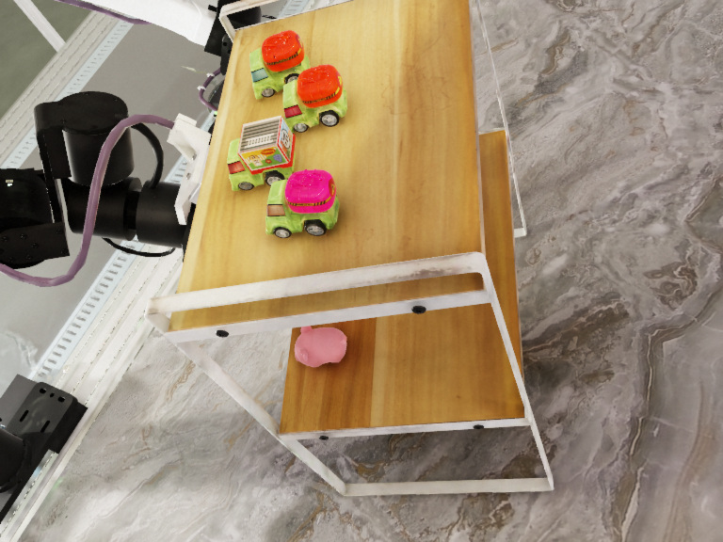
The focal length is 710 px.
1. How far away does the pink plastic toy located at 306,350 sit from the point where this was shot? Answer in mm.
Its depth is about 583 mm.
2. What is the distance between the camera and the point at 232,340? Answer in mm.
I'd say 855 mm.
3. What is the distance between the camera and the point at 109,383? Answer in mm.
It's roughly 884 mm from the lens.
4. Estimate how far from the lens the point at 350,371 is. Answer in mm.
It's roughly 588 mm from the lens.
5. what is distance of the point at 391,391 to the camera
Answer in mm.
Approximately 566 mm.
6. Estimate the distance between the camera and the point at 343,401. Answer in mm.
About 575 mm.
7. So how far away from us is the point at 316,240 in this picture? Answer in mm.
Approximately 445 mm.
